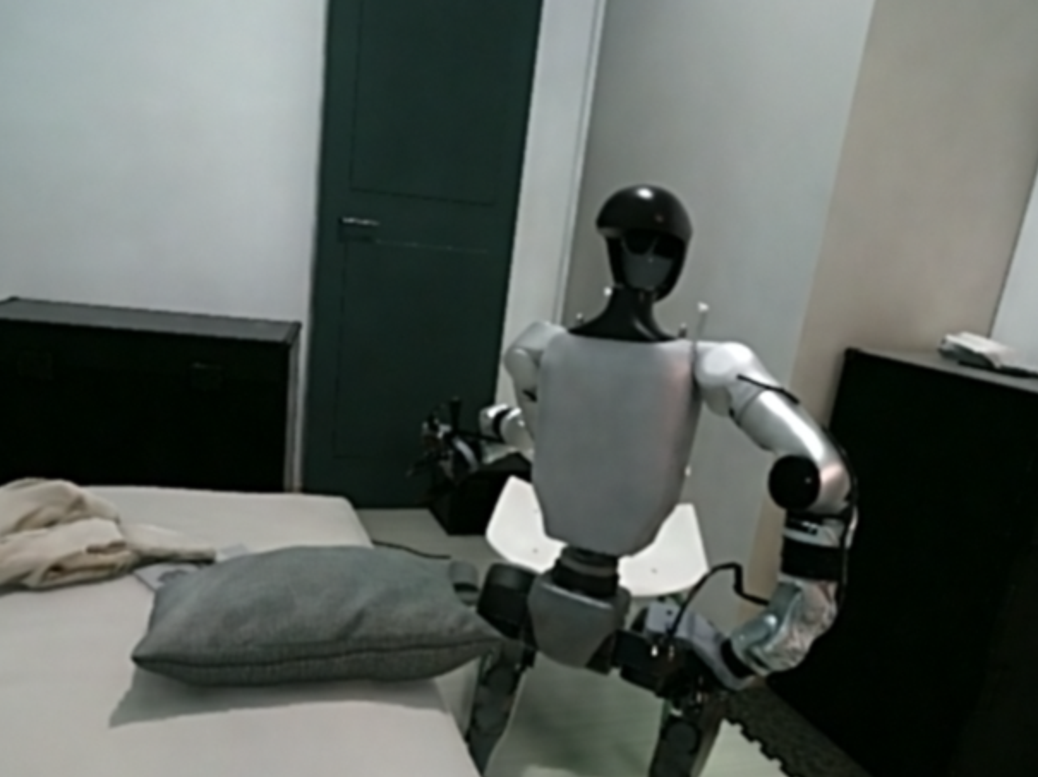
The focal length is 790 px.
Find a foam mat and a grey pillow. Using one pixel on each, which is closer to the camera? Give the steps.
Foam mat: pixel (820, 769), depth ≈ 166.2 cm
Grey pillow: pixel (380, 606), depth ≈ 97.6 cm
Compare the depths: 97.6 < 166.2
Closer to the camera: grey pillow
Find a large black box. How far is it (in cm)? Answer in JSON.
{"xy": [261, 350], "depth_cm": 212.1}
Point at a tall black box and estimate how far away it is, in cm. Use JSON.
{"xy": [977, 712], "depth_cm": 145.2}
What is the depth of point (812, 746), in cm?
173.6
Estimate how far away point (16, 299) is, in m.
2.385
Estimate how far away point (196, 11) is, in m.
2.343
